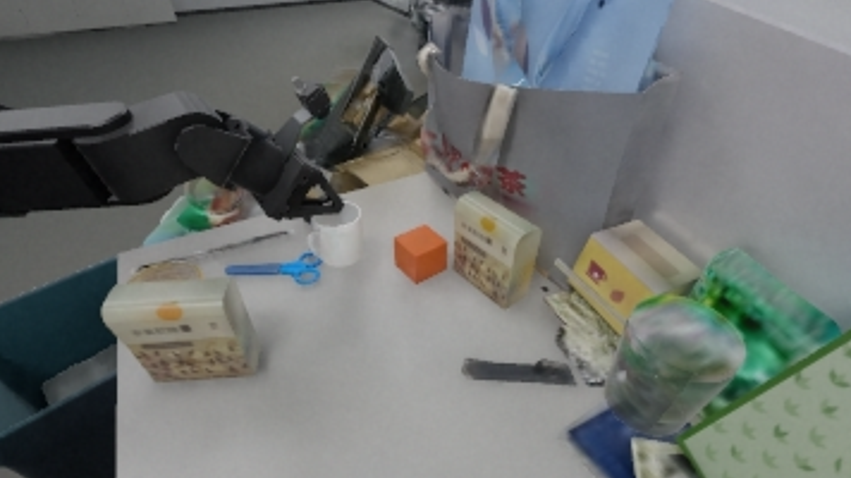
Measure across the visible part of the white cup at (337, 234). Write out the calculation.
Physical size ~ 6.0 cm
Opposite edges: (311, 234), (363, 234)
Size in the image = 363 - 311 = 52 px
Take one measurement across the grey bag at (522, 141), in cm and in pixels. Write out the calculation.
Physical size ~ 27.7 cm
Opposite edges: (427, 108), (642, 183)
Size in the image = sqrt((642 - 427)**2 + (183 - 108)**2) = 228 px
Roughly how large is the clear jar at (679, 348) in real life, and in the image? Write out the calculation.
Physical size ~ 13.1 cm
Opposite edges: (628, 425), (708, 306)
Size in the image = sqrt((708 - 628)**2 + (425 - 306)**2) = 143 px
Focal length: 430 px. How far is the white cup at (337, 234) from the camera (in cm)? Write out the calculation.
Distance from the camera = focal length * physical size / size in the image = 430 * 6.0 / 52 = 49.6 cm
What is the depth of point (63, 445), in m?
0.708
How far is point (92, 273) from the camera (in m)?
0.906
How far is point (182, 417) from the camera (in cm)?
42.5
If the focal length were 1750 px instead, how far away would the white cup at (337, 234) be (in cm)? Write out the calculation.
Distance from the camera = focal length * physical size / size in the image = 1750 * 6.0 / 52 = 201.9 cm
